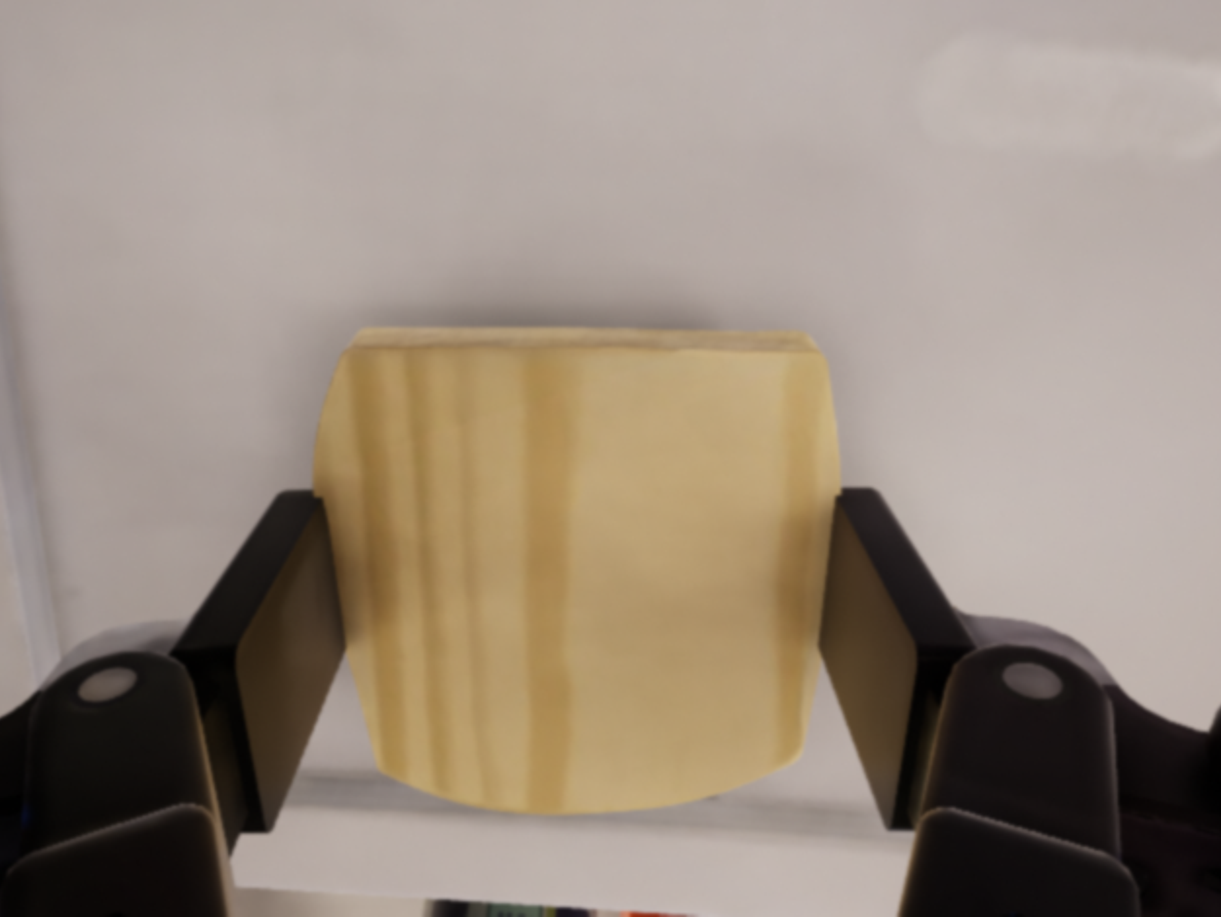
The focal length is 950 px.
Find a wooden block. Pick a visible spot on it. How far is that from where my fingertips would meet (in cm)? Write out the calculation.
Where the fingertips would meet: at (579, 529), depth ~ 12.8 cm
Wooden block: at (580, 494), depth ~ 11.4 cm
Forward = object depth - fingertip depth = 11.4 - 12.8 = -1.4 cm
Right of the fingertips ~ 0.0 cm
Down from the fingertips ~ -0.5 cm
Distance = sqrt(forward**2 + right**2 + down**2) = sqrt((-1.4)**2 + 0.0**2 + (-0.5)**2) = 1.5 cm
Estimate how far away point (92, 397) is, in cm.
13.6
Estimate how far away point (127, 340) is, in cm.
13.3
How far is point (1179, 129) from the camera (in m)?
0.121
